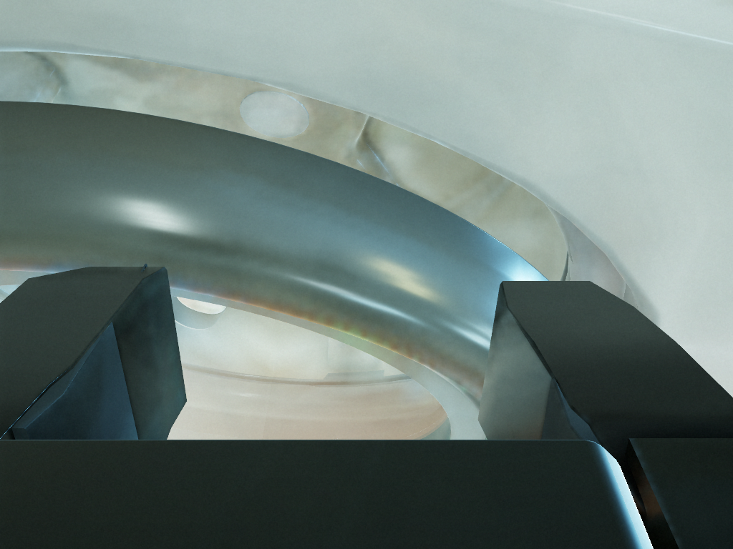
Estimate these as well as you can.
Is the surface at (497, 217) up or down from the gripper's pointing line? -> down
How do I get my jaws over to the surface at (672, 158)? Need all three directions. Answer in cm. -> right: 6.0, then up: 0.9, then forward: 4.0
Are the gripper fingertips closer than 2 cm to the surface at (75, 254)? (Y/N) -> N
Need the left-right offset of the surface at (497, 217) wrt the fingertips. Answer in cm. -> right: 6.5
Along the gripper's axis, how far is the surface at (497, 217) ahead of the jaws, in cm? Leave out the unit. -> 22.0
